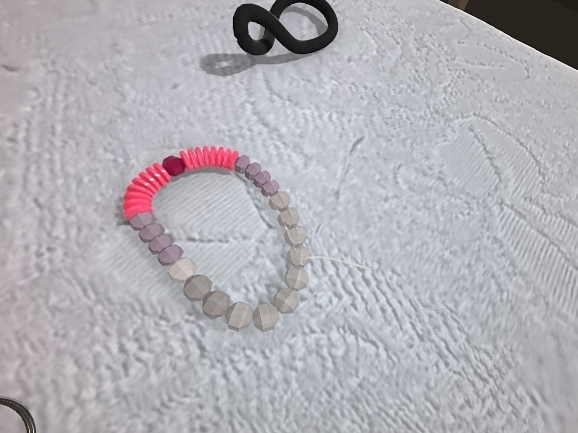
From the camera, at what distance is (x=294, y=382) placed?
0.213 ft

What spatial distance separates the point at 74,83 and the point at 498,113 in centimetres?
17.9

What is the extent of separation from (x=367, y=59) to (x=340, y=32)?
0.02 m

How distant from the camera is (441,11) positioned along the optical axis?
15.9 cm

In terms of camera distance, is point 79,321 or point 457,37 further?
point 457,37

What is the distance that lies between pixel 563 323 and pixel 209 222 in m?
0.11

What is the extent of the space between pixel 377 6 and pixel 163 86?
0.14m

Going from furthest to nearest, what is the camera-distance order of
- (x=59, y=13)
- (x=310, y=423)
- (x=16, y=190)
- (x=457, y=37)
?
(x=457, y=37)
(x=59, y=13)
(x=16, y=190)
(x=310, y=423)

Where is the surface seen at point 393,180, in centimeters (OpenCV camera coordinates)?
(4.0, -1.3, 9.4)

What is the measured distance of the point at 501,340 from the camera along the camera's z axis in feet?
0.23

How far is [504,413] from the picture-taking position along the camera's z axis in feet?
0.20

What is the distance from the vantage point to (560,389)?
63mm

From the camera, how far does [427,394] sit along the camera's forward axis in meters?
0.06

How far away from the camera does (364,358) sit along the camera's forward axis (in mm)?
67

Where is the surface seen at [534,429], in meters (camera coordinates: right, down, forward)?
(0.062, 0.054, 0.059)

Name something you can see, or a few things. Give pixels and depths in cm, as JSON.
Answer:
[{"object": "black hair tie", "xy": [240, 15], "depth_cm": 9.3}, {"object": "metallic band", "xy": [31, 426], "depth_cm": 5.8}]

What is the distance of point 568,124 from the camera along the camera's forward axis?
11.4 cm
